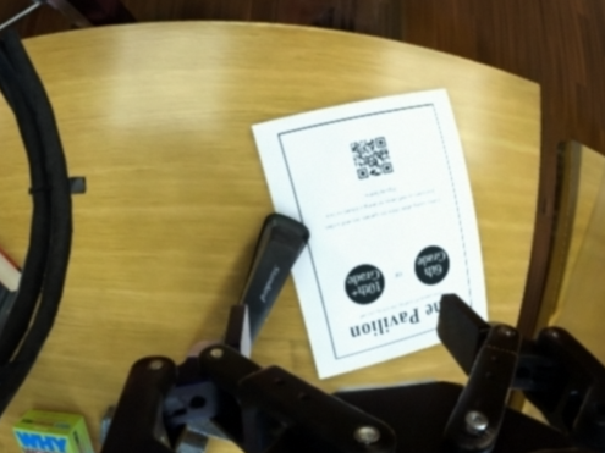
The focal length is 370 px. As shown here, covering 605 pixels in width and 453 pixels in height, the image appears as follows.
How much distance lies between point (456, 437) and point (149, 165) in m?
0.363

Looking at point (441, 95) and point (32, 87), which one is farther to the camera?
point (441, 95)

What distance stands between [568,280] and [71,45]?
2.207 feet

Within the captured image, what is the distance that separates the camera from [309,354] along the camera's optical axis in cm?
38.8

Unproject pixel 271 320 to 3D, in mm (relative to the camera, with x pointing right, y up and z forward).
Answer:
(-32, -99, 381)

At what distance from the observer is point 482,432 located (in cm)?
6.5

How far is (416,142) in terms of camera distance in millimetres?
380

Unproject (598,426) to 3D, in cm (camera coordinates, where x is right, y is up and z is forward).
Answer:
(7.7, -4.7, 6.4)

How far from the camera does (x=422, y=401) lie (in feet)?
0.281

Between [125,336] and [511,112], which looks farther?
[511,112]

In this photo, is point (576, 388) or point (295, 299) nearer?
point (576, 388)

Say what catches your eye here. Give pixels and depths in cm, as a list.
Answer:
- black stapler [269,263]: 31.9 cm
- white paper [368,175]: 37.7 cm

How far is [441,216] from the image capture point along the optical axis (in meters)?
0.389

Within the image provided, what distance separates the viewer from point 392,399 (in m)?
0.087

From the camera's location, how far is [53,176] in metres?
0.074

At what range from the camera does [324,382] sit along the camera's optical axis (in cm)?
39.3

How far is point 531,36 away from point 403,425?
1615mm

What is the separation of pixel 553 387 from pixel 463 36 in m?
1.352
